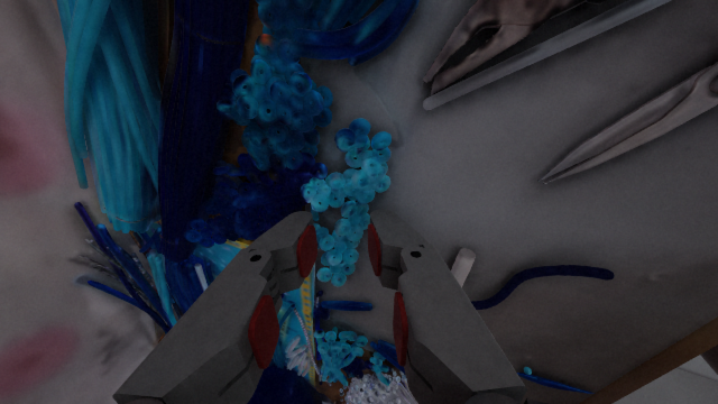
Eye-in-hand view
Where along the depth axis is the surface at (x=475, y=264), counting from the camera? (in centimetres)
Approximately 18.9 cm.

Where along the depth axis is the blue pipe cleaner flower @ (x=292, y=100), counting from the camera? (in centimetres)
Approximately 14.8 cm.

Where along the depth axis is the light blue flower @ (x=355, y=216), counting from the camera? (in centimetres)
Approximately 18.8 cm.

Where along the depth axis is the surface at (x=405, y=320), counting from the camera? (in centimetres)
Approximately 9.4 cm.

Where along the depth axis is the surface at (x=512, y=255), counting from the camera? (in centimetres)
Approximately 17.4 cm.

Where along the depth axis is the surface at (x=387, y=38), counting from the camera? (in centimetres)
Approximately 13.1 cm.

